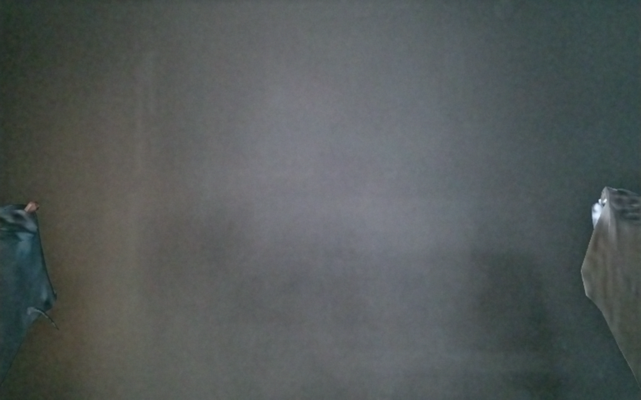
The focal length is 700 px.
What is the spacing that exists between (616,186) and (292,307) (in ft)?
0.177

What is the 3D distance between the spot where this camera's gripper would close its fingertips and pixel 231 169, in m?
0.028

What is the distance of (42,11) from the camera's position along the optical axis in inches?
4.57

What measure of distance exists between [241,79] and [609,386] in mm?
75

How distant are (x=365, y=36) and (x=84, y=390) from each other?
0.072 metres

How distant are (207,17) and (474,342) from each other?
6.7 centimetres

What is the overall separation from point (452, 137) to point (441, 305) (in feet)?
0.087

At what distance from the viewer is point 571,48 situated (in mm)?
111

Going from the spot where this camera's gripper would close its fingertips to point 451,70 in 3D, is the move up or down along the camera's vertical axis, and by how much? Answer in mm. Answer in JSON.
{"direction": "up", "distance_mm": 24}

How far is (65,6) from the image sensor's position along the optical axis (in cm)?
11.6

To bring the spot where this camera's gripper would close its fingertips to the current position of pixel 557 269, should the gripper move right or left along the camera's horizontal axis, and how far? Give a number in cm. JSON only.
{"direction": "right", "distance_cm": 3.7}

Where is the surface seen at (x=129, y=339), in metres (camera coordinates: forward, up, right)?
(0.111, -0.022, -0.030)

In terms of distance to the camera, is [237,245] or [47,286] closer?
[47,286]

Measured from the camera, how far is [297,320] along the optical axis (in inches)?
4.34

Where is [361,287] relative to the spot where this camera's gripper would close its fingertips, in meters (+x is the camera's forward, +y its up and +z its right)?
(0.020, -0.010, 0.006)

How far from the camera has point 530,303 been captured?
10.8 centimetres

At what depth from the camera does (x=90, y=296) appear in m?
0.112

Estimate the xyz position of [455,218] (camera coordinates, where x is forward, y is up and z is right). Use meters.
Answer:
(0.110, -0.003, 0.021)

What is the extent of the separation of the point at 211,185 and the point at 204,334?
24 mm

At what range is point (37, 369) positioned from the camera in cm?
11.2

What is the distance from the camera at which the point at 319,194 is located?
0.111m

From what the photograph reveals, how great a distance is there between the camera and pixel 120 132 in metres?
0.114

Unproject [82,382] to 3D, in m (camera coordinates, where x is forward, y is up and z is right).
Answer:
(0.111, -0.029, -0.038)

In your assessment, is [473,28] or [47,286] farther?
[473,28]
